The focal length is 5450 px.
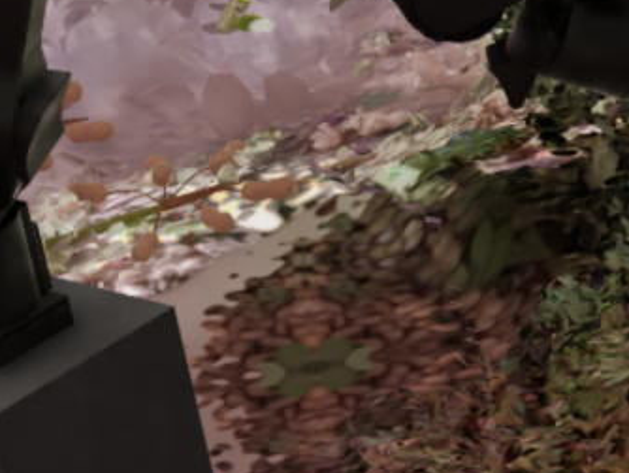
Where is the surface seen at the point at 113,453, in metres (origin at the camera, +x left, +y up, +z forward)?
(0.109, -0.118, 2.960)

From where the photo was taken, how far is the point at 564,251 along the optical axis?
323.4 cm

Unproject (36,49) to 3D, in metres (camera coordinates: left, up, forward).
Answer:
(0.148, 0.099, 2.905)

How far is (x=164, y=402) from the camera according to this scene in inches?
117.35

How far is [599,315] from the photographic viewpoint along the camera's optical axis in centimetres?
305.7

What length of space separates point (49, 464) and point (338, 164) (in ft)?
1.835

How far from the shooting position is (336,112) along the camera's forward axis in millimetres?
3538

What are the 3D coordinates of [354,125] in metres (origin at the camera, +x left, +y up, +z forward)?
(-0.026, 0.072, 3.519)

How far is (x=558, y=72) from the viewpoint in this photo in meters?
2.794

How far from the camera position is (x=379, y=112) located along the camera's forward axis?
3523 mm

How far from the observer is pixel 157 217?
340.5 cm

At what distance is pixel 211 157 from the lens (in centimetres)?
346.7

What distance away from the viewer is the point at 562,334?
3.065 metres
